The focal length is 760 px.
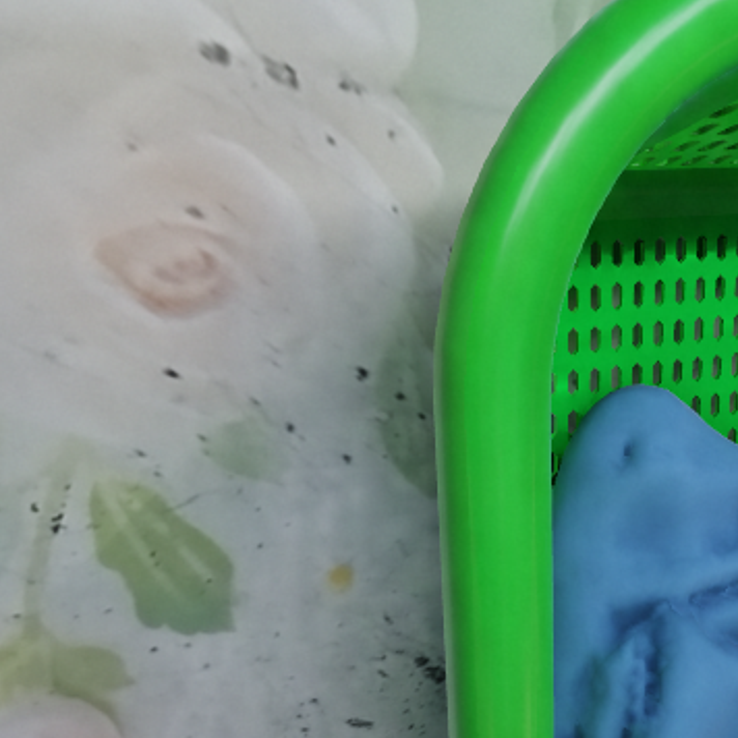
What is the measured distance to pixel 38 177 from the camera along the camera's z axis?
0.183 m

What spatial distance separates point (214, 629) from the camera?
21.2 centimetres

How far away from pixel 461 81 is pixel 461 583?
0.439 feet

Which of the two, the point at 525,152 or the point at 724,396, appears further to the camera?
the point at 724,396

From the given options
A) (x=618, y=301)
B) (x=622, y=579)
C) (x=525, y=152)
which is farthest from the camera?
(x=618, y=301)

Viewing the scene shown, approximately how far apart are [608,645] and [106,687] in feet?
0.437

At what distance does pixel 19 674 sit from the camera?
0.672 ft

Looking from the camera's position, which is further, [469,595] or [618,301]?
[618,301]

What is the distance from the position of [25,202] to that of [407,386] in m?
0.099

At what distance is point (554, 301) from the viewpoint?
0.105 metres

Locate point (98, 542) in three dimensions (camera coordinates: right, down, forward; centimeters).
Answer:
(-6.7, 4.4, 20.2)

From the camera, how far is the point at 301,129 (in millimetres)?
190

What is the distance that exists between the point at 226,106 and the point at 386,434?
0.091 metres

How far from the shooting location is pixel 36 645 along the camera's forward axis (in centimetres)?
20.4

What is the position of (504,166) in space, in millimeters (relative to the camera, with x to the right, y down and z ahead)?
(18, -27, 102)

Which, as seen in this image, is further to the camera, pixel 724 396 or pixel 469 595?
pixel 724 396

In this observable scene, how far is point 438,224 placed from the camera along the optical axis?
201 mm

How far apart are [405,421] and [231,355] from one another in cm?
4.9

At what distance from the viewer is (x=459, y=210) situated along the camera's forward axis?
7.91 inches

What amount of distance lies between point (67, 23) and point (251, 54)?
0.127 ft

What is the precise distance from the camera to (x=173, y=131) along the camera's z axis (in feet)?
0.609

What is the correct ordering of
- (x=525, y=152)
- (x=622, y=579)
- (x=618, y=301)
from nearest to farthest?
(x=525, y=152)
(x=622, y=579)
(x=618, y=301)

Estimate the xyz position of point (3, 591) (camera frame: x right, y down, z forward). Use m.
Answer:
(-0.090, 0.056, 0.200)
